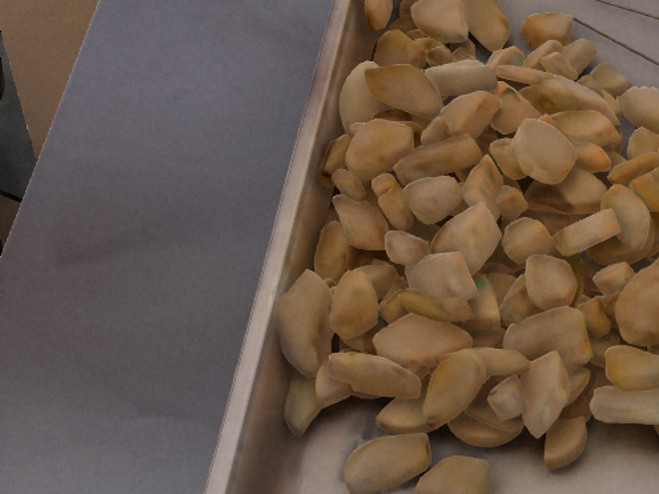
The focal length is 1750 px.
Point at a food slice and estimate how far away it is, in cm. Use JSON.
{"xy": [416, 87], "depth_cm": 87.9}
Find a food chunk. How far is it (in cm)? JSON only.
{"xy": [309, 313], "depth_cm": 82.6}
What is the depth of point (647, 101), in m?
0.92
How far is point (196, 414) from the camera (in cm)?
84.4
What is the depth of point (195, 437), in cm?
83.8
